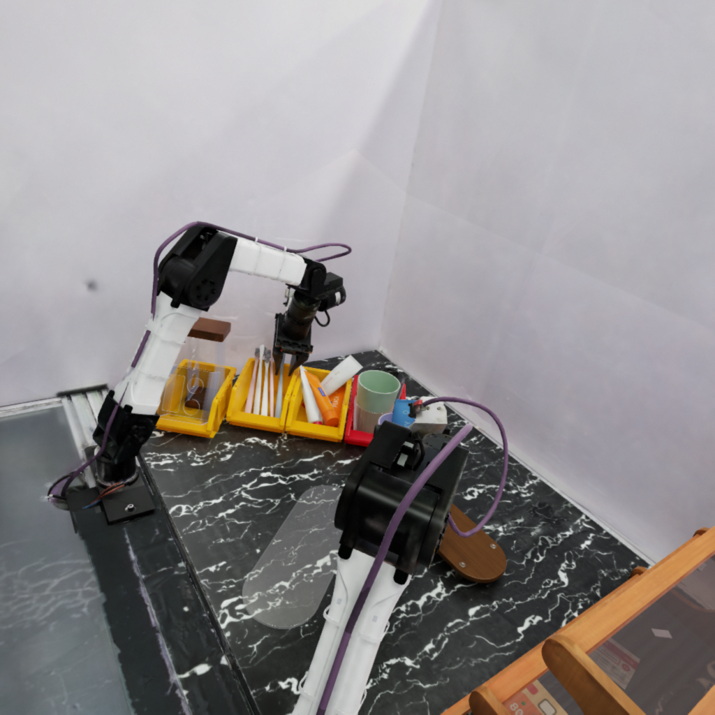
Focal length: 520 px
Question: Quick one: depth of the green cup at 372,387? (Unit: m)
Answer: Its depth is about 1.110 m.

Question: What's the z-distance of the clear oval tray at 292,556 from the camera? (Unit: m)
Answer: It's roughly 0.821 m from the lens.

Question: Please identify which of the orange toothpaste tube at 324,406 and the spot at pixel 151,524 is nearest the camera.
Answer: I'd say the spot at pixel 151,524.

